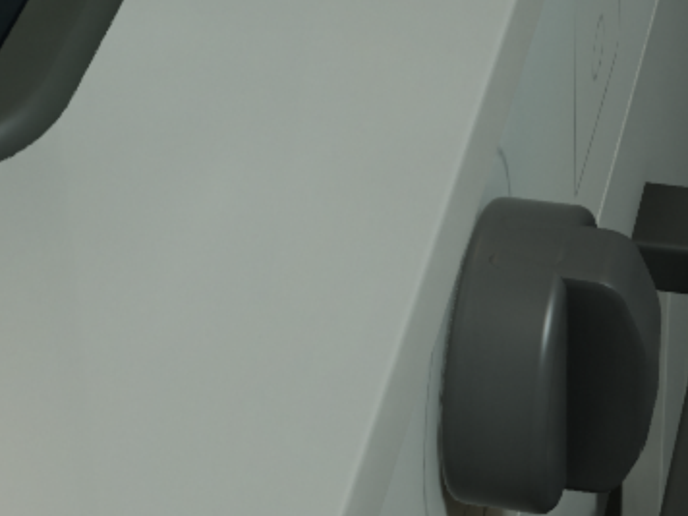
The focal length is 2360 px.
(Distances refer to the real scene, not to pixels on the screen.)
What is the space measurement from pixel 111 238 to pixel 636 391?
0.09 m

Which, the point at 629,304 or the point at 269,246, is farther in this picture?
the point at 629,304

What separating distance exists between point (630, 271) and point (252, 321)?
0.08m

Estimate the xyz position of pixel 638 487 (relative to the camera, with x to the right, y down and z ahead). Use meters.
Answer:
(0.078, 0.061, 0.622)

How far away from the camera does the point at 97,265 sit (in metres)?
0.23

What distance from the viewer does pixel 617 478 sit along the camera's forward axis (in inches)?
12.09

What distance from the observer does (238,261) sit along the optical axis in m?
0.22

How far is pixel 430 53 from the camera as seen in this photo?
9.69 inches

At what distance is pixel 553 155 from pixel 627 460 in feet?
0.21

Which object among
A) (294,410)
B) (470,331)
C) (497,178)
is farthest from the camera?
(497,178)

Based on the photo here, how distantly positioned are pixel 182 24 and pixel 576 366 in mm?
73

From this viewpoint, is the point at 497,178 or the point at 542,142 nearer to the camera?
the point at 497,178

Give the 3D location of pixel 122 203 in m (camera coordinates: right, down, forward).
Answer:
(-0.022, -0.005, 0.232)

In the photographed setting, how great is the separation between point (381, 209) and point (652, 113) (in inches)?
10.29

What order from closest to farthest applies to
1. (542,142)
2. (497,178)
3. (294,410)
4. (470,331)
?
1. (294,410)
2. (470,331)
3. (497,178)
4. (542,142)

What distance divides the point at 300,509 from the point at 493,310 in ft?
0.29

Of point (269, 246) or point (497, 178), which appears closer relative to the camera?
point (269, 246)

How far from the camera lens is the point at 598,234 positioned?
291 millimetres

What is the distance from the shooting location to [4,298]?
222 millimetres

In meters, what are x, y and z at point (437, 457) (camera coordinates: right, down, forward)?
(0.012, 0.025, 0.292)

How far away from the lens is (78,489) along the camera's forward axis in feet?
0.67

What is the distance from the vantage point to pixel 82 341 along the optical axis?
0.22 meters

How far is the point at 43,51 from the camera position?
0.805 feet
